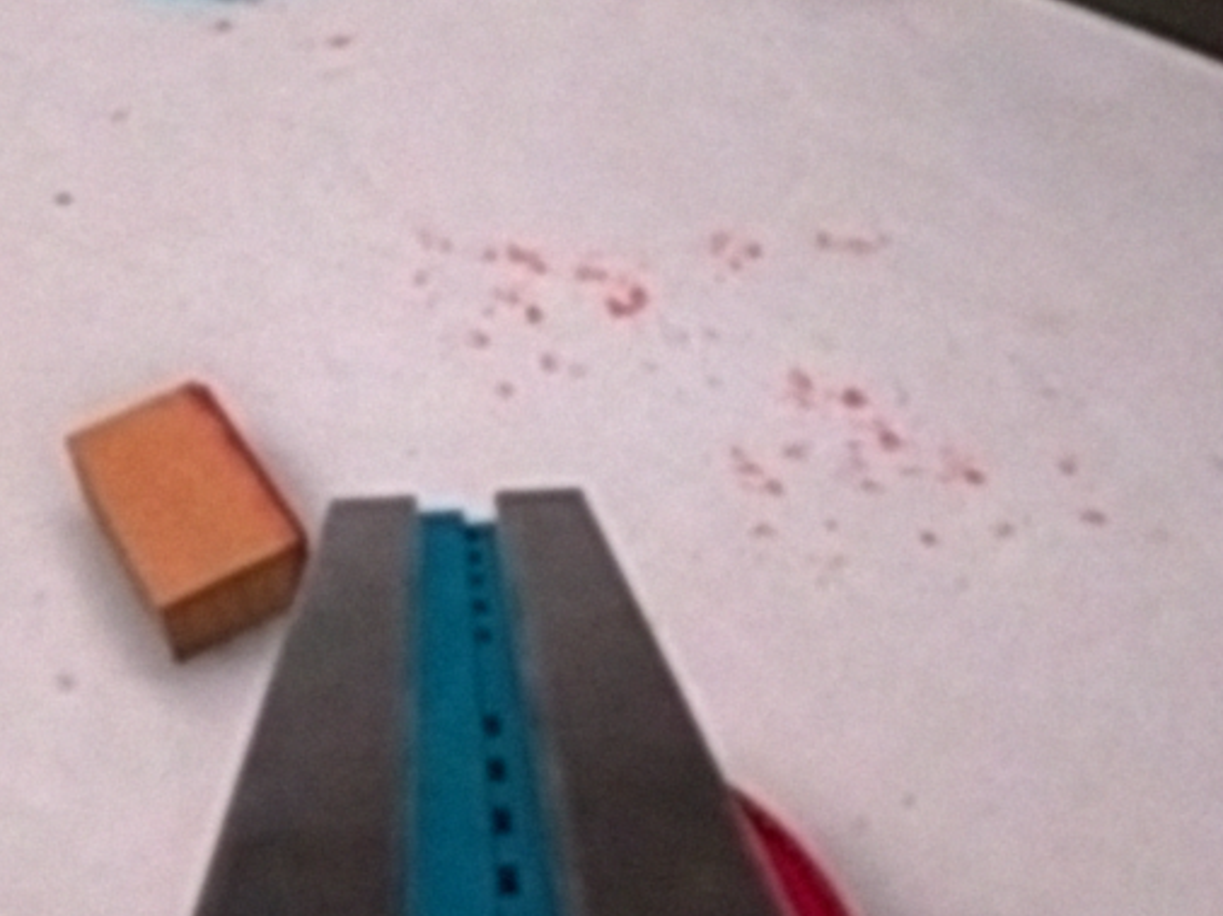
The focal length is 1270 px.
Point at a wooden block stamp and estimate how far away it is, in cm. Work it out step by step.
Location: (153, 472)
Endpoints: (116, 556), (267, 474)
Size in pixels = √((267 − 116)² + (556 − 474)²) = 172 px
Physical size ≈ 2.4 cm
Distance from the camera = focal length × physical size ÷ size in pixels = 1270 × 2.4 ÷ 172 = 17.7 cm
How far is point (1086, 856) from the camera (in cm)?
15.4
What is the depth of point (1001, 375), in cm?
20.9
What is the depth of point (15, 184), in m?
0.24
